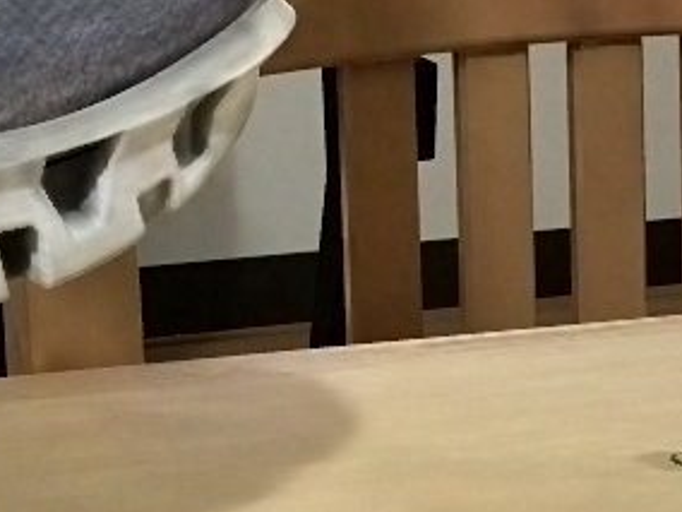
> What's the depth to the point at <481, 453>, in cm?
53.4
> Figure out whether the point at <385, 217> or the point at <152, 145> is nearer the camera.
point at <152, 145>
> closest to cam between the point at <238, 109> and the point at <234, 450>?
point at <238, 109>
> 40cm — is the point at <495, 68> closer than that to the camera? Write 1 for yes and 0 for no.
0
